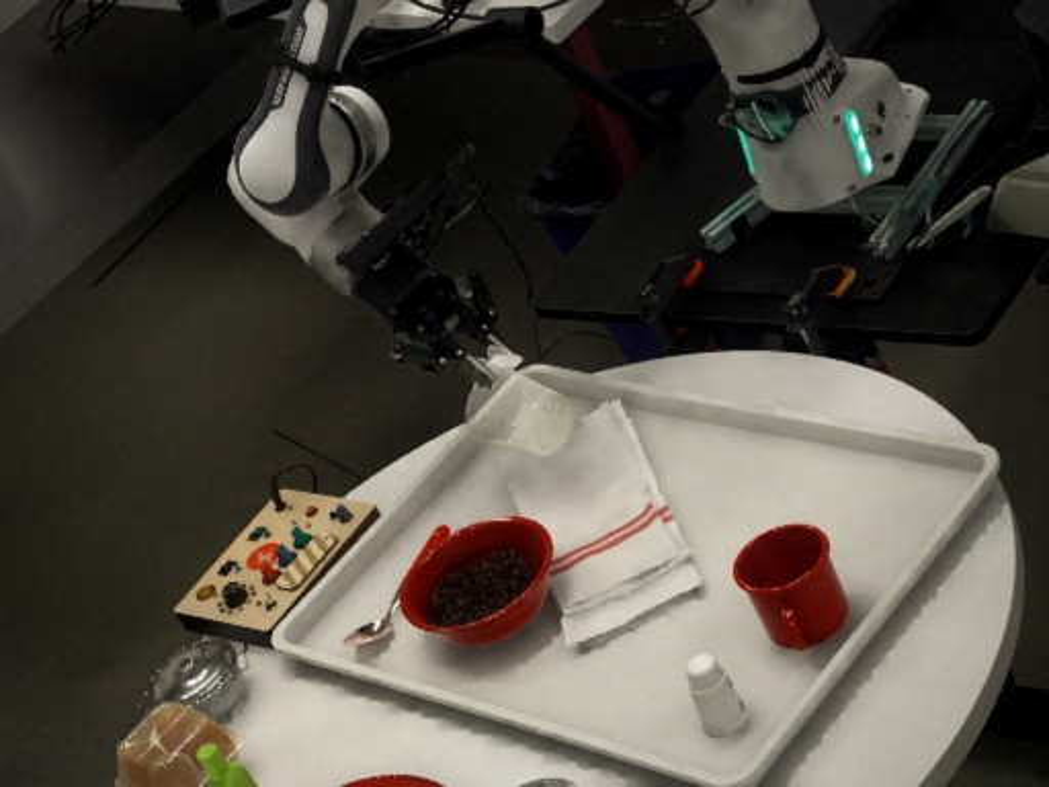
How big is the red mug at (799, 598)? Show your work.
Real size ~ 11.5 cm
Opposite edges: (766, 530), (822, 643)
Size in pixels = sqrt((822 - 766)**2 + (643 - 530)**2) = 126 px
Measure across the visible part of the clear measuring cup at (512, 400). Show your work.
Real size ~ 10.4 cm
Opposite edges: (471, 390), (571, 416)
Size in pixels = sqrt((571 - 471)**2 + (416 - 390)**2) = 103 px
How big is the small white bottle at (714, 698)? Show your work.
Real size ~ 7.7 cm
Opposite edges: (694, 658), (731, 733)
Size in pixels = sqrt((731 - 694)**2 + (733 - 658)**2) = 84 px
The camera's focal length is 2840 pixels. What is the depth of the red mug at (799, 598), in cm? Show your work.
Depth = focal length * real size / size in pixels = 2840 * 11.5 / 126 = 259.2 cm
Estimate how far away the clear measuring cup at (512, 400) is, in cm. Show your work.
Depth = focal length * real size / size in pixels = 2840 * 10.4 / 103 = 286.8 cm
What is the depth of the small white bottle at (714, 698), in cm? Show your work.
Depth = focal length * real size / size in pixels = 2840 * 7.7 / 84 = 260.3 cm
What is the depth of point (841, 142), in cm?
301.0
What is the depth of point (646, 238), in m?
3.244
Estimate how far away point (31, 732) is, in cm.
431.5
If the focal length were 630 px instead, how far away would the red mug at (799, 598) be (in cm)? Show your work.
Depth = focal length * real size / size in pixels = 630 * 11.5 / 126 = 57.5 cm
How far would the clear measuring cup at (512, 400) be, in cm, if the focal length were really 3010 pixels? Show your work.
Depth = focal length * real size / size in pixels = 3010 * 10.4 / 103 = 303.9 cm
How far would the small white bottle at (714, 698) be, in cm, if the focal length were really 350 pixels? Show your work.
Depth = focal length * real size / size in pixels = 350 * 7.7 / 84 = 32.1 cm
